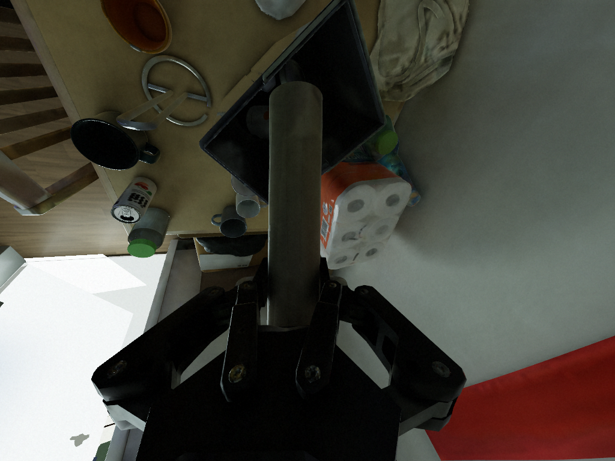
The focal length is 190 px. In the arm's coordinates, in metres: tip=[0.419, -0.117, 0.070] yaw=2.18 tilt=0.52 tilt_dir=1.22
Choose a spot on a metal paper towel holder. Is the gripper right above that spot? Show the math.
Metal paper towel holder: at (132, 114)
Going straight down, the gripper lands at: (290, 250)
Gap right in the image ≈ -0.155 m
Gap up in the image ≈ 0.078 m
Image right, in the arm's axes = (cos(yaw), sin(yaw)) = (cos(2.18), sin(2.18)) = (-0.572, 0.820)
Image up, in the arm's axes = (-sin(yaw), cos(yaw)) = (-0.820, -0.572)
Move = gap right × image right + gap up × image up = -0.155 × (-0.572, 0.820) + 0.078 × (-0.820, -0.572) = (0.025, -0.172) m
Target = tip + move = (0.419, -0.117) + (0.025, -0.172) = (0.444, -0.289) m
Length of the move = √(0.025² + (-0.172)²) = 0.174 m
Lined up (within 0.02 m)? 0.174 ≥ 0.02, so no
